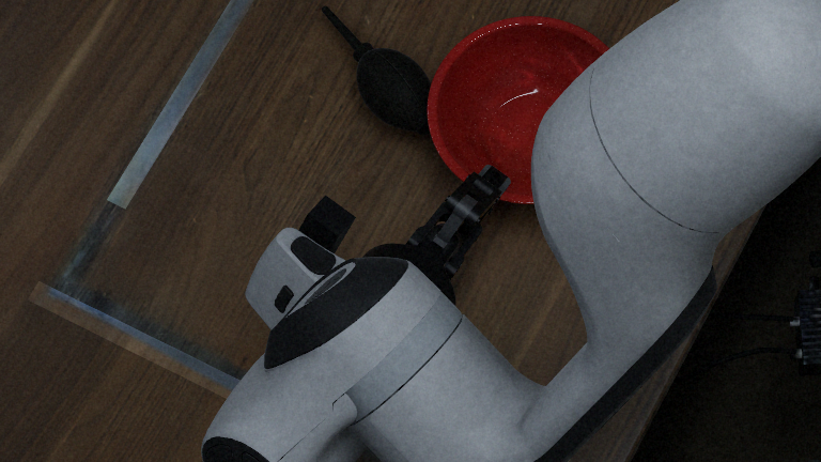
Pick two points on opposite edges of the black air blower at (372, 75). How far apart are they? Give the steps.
Physical span: about 4.5 cm
Opposite edges: (360, 95), (389, 48)
Span in the image = sqrt((389 - 360)^2 + (95 - 48)^2) = 55 px
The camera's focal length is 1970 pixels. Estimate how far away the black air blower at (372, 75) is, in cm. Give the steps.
Depth = focal length * physical span / span in the image = 1970 * 4.5 / 55 = 161.2 cm
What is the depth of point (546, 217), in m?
1.004
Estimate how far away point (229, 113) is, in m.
1.630
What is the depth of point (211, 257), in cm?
158.3
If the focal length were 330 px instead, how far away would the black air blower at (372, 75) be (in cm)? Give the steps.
Depth = focal length * physical span / span in the image = 330 * 4.5 / 55 = 27.0 cm
